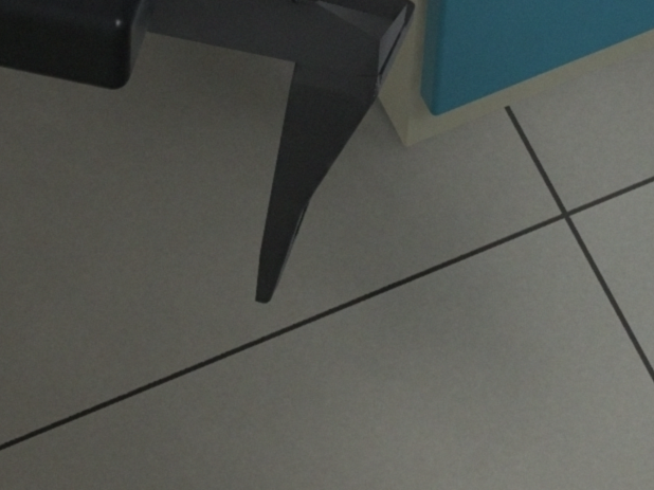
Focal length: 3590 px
> distance the point at <141, 436> and the point at <122, 242>
Measure in metres. Just the number.
0.1
> How far is it from the point at <591, 453> over to the point at <25, 95>? Measure in metres. Just the number.
0.4
> What's the range from the camera to the point at <425, 274>? Measure in metres. Just the number.
1.9
> Is distance camera to the point at <432, 227> smaller than 3m? True or false?
true
> Relative to the camera, is the point at <289, 108> nearer than the point at <122, 242>? True or false?
true
